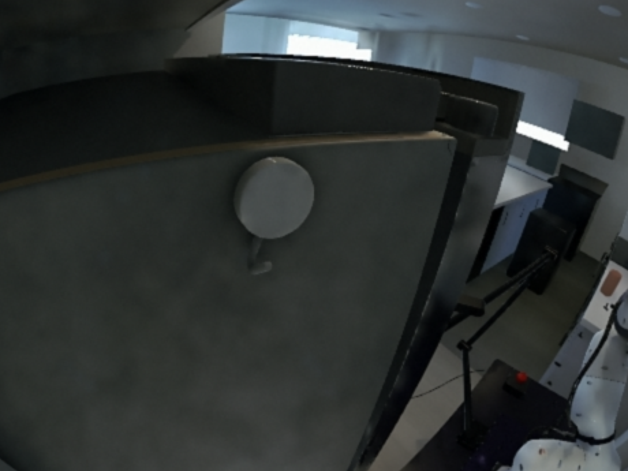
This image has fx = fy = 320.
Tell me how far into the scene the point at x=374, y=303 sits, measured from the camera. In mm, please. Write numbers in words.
two hundred twelve millimetres
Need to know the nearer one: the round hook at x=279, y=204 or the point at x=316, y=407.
the round hook at x=279, y=204
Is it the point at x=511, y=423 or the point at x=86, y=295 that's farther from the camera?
the point at x=511, y=423
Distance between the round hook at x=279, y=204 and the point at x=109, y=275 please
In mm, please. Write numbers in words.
seventy-five millimetres
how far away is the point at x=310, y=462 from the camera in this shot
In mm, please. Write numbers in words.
three hundred thirty-four millimetres
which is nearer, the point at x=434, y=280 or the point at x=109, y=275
the point at x=109, y=275
